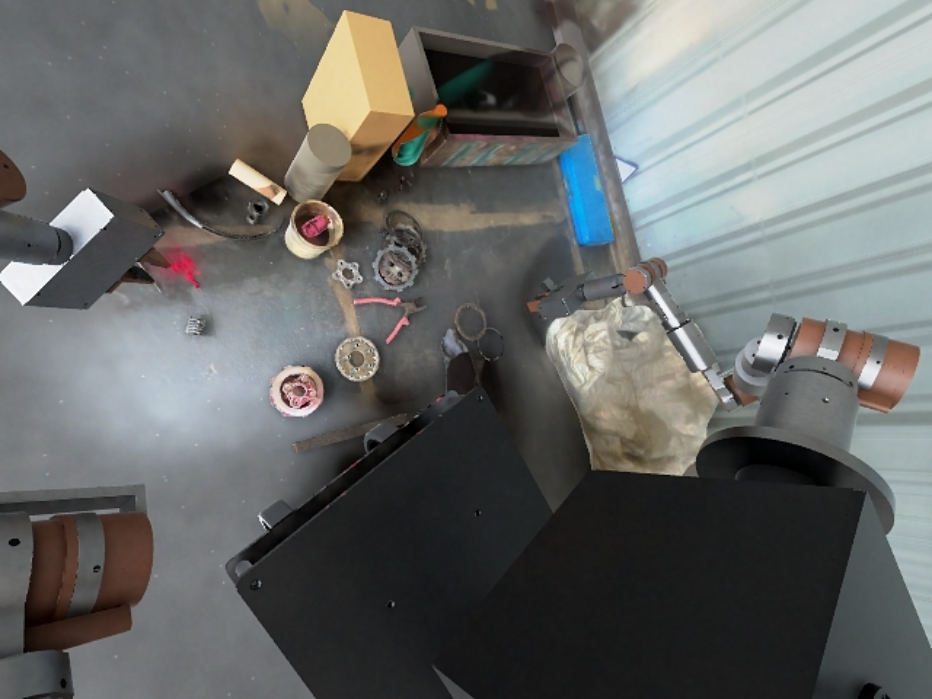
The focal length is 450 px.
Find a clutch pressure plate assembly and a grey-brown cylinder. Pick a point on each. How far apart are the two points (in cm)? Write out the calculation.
Clutch pressure plate assembly: pixel (296, 382), depth: about 95.5 cm
Grey-brown cylinder: pixel (322, 144), depth: about 91.9 cm
Difference across the image: about 48.8 cm
Depth difference = 95.5 - 91.9 = 3.6 cm
Straight-line distance = sqrt(difference across the image^2 + depth difference^2) = sqrt(48.8^2 + 3.6^2) = 48.9 cm
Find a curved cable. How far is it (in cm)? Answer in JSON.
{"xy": [187, 214], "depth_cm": 92.1}
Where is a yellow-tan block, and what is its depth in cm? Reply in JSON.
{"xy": [380, 96], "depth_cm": 88.8}
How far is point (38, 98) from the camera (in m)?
0.823
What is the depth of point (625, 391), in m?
1.458
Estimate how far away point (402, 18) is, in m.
1.334
